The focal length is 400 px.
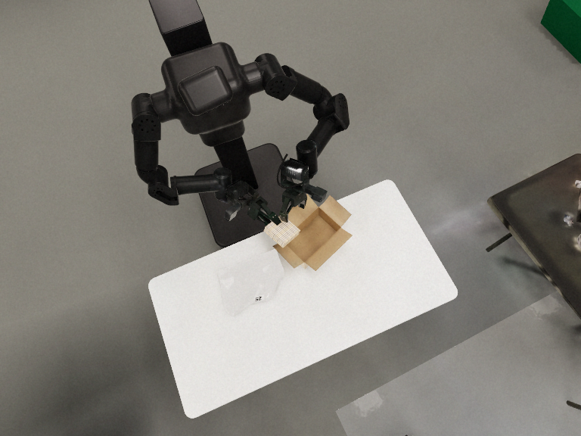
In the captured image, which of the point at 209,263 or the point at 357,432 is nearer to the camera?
the point at 209,263

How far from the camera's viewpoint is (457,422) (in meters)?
2.141

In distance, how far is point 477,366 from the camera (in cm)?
223.3

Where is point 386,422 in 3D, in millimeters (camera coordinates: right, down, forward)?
(524, 1111, 2163)

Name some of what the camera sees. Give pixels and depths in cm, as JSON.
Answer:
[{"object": "translucent plastic packaging", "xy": [253, 272], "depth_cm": 171.6}, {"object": "beige plaid box", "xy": [281, 235], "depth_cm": 151.4}]

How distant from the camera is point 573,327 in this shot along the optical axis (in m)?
2.274

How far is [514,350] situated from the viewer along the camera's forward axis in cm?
225.0

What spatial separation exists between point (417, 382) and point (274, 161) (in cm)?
154.3

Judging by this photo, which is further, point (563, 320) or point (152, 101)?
point (563, 320)

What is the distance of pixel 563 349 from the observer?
2237 mm

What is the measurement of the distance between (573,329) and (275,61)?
222.9cm

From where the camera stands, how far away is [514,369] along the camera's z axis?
221.6 cm

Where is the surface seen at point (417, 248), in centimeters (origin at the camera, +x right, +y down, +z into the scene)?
(54.5, 13.2, 171.3)

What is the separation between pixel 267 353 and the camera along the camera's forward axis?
5.246 feet

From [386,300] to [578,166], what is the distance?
44.32 inches

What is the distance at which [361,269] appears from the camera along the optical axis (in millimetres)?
1697

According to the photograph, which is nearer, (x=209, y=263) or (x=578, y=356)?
(x=209, y=263)

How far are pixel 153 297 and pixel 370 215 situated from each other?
1.013m
